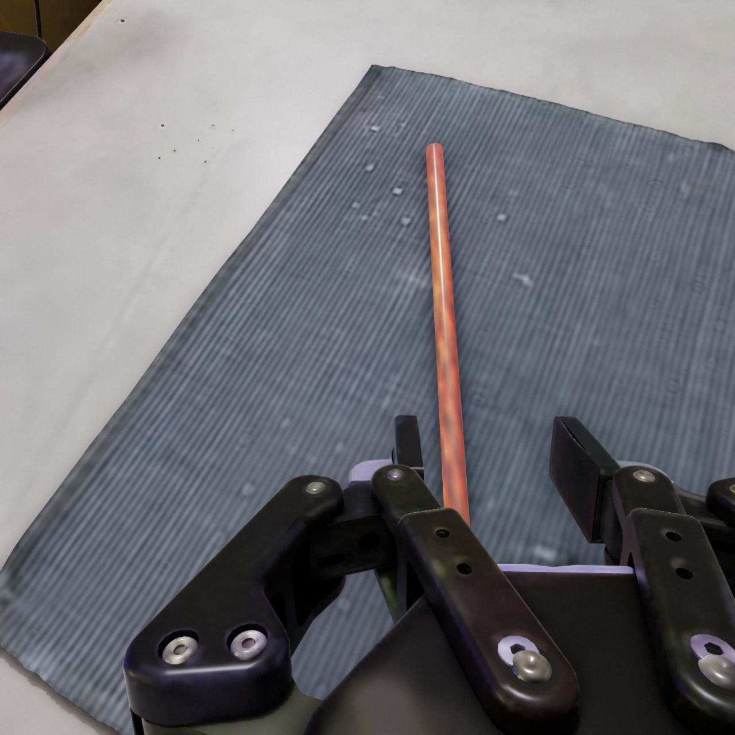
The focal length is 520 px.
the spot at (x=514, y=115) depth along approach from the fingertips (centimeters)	15.9
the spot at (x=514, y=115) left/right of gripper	right
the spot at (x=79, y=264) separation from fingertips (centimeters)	20.9
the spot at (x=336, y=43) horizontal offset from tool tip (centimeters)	left 6.7
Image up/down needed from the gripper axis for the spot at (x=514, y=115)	up
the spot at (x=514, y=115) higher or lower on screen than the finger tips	higher
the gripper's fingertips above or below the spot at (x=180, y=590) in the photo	above
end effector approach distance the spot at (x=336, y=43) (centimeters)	21.3
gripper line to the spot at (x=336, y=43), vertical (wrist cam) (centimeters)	up 16.9
